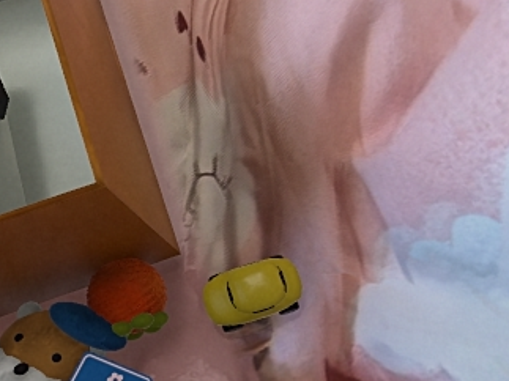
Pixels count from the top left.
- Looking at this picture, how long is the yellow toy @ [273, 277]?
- Around 5.2 cm long.
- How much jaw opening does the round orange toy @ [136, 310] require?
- Close to 4.3 cm.
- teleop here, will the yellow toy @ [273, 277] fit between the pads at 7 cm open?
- Yep.
